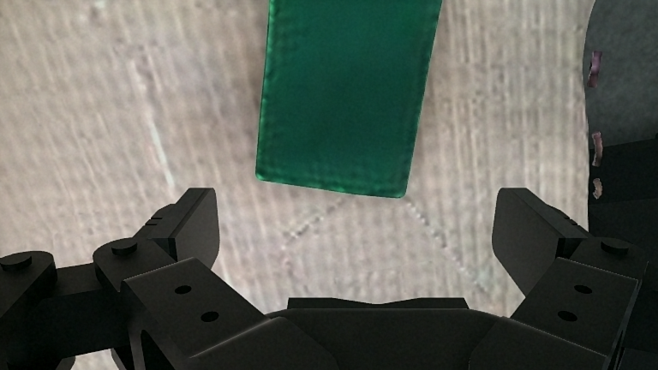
What up/down adjustment of the end effector, in its own frame, centers it on the spot at (493, 293), in cm? Write numbers in words. down eight centimetres
Robot, how far forward along the gripper's axis is the spot at (493, 293) from your fingertips, in cm? Write numbers in words. eight centimetres
Given the gripper's current pointing direction, how far ahead of the fingertips is the spot at (457, 218), in cm? Write numbers in words. eight centimetres
Tell me the along-axis distance from the gripper's tips to the spot at (38, 205). (Unit: cm) Write numbers in words. eight centimetres
For alignment with the spot at (38, 205), is a left correction of the hand required? yes
aim check on the spot at (457, 218), tolerance 3 centimetres no
Which side would I find the spot at (493, 293) on relative to my fingers, left or right? right
